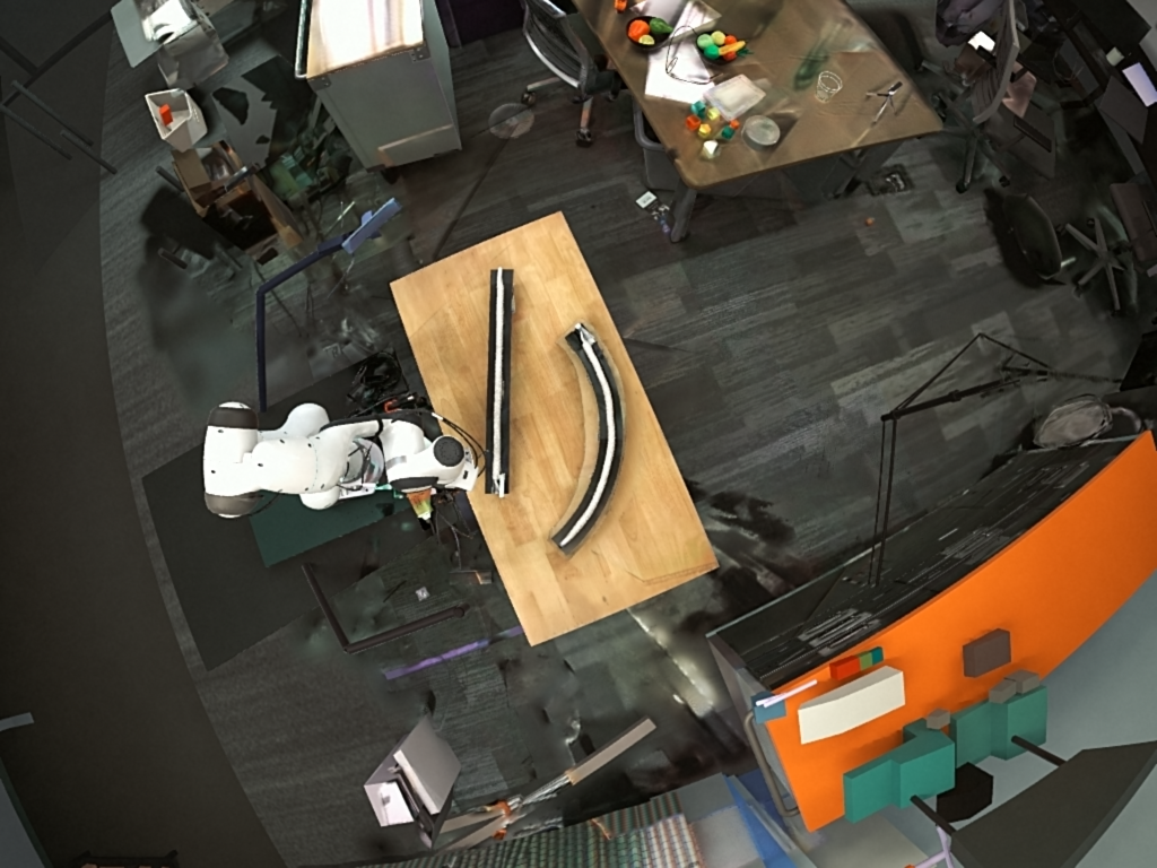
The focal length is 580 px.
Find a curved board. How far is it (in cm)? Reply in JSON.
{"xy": [583, 365], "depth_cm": 165.3}
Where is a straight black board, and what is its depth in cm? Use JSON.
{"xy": [505, 417], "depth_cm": 163.7}
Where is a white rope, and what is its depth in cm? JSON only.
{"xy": [501, 288], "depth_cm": 166.6}
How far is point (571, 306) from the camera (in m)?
1.732
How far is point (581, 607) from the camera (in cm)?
163.2
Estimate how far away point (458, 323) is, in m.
1.731
